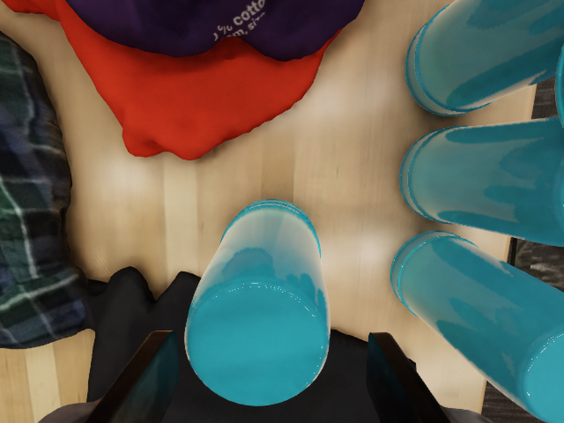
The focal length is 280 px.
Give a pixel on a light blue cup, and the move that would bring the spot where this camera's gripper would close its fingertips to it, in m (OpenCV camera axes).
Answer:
[272,297], offset (0.000, -0.019, -0.006)

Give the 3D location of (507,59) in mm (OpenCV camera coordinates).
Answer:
(108, -73, 132)

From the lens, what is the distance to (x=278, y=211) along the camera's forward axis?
0.179m

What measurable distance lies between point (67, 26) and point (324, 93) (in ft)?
0.575

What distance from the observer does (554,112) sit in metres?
1.167

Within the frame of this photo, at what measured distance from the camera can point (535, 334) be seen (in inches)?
4.62

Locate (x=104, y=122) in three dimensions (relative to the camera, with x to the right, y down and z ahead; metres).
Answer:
(-0.138, -0.069, 0.214)

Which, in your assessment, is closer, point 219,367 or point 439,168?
point 219,367

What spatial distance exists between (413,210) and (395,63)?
0.113 m

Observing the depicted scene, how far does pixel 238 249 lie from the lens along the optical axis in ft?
0.378

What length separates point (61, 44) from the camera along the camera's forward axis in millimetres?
205

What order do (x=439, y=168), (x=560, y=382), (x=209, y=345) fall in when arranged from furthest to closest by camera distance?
1. (x=439, y=168)
2. (x=560, y=382)
3. (x=209, y=345)

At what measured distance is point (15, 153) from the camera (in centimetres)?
18.6

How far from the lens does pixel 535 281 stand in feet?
0.467

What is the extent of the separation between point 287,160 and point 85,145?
6.27 inches

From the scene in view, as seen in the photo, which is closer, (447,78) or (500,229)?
(500,229)

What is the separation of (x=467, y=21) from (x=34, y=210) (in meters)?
0.292

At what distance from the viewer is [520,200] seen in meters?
0.118
